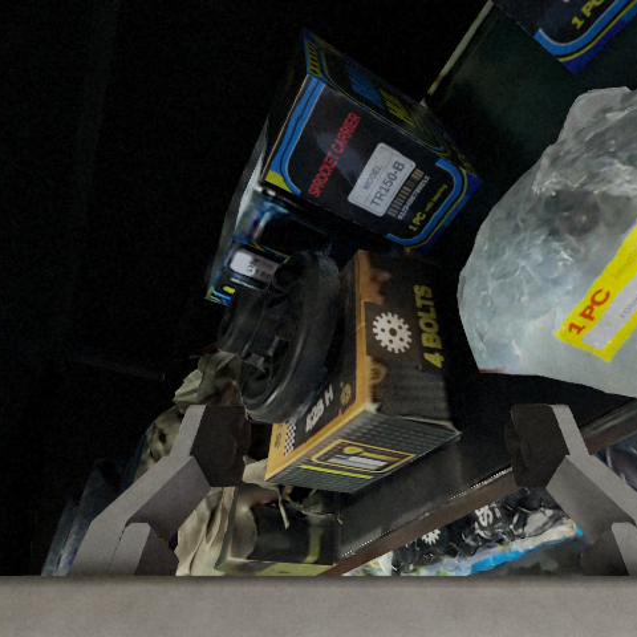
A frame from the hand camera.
- fingertips to the black sprocket carrier box near (389,140) along approach axis: 0.216 m
- the black sprocket carrier box near (389,140) lateral displacement from the jaws: 0.011 m right
- the black orange box near (366,374) ahead of fingertips along the approach axis: 0.079 m
